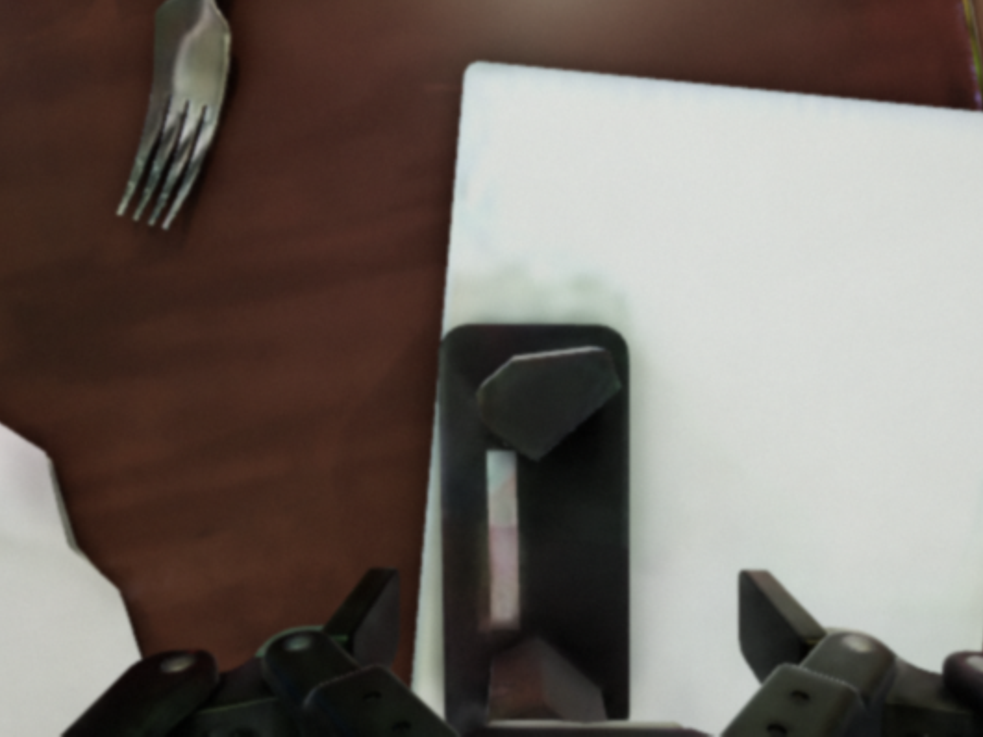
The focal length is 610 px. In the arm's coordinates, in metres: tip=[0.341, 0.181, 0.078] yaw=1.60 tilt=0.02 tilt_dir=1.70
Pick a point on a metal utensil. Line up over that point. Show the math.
Metal utensil: pixel (200, 56)
Where the gripper would land: (559, 548)
Gap right in the image: about -0.119 m
Gap up in the image: about 0.163 m
Image right, in the arm's axes = (cos(yaw), sin(yaw)) = (cos(1.60), sin(1.60)) = (-0.029, 1.000)
Image up, in the arm's axes = (-sin(yaw), cos(yaw)) = (-1.000, -0.029)
Move = gap right * image right + gap up * image up = -0.119 * (-0.029, 1.000) + 0.163 * (-1.000, -0.029) = (-0.160, -0.124) m
Goal = tip + move = (0.341, 0.181) + (-0.160, -0.124) = (0.181, 0.057) m
Length of the move = sqrt((-0.160)^2 + (-0.124)^2) = 0.202 m
Lined up before the move (within 0.02 m)? 0.202 >= 0.02, so no
